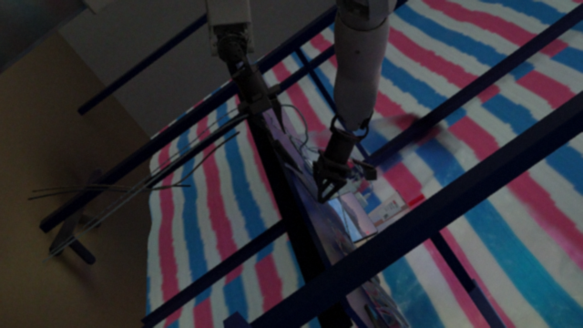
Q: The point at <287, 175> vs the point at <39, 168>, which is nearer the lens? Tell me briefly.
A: The point at <287, 175> is nearer the lens.
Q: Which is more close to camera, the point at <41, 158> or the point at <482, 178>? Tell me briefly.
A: The point at <482, 178>.
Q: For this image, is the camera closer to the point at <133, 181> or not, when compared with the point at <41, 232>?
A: no
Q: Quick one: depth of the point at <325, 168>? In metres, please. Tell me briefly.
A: Maybe 1.63 m.
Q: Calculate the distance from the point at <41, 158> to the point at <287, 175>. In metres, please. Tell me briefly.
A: Just about 1.26 m.
